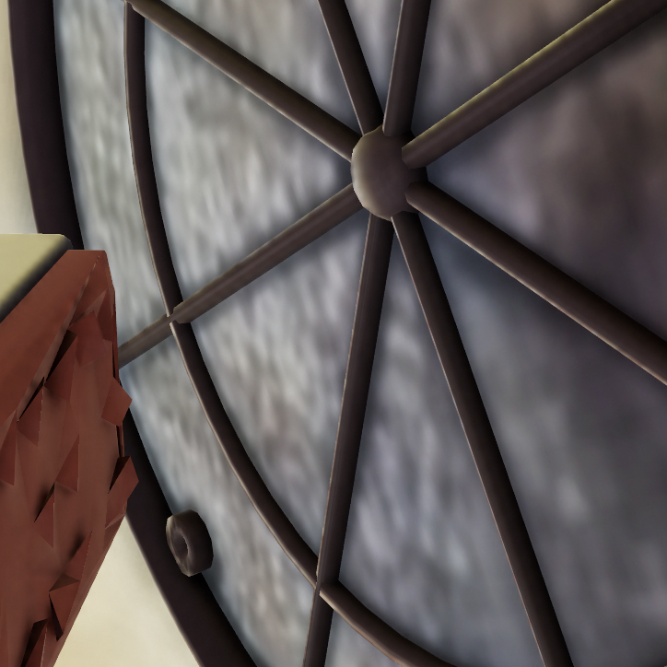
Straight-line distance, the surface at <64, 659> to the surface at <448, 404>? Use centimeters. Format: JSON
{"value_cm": 10.0}
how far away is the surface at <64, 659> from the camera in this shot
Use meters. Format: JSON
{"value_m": 0.202}
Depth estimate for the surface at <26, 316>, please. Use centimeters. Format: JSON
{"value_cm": 6.3}
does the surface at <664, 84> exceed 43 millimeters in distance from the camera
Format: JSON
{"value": true}
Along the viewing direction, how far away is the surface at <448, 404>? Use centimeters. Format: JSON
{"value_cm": 12.8}
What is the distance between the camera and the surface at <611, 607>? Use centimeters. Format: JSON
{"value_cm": 11.5}
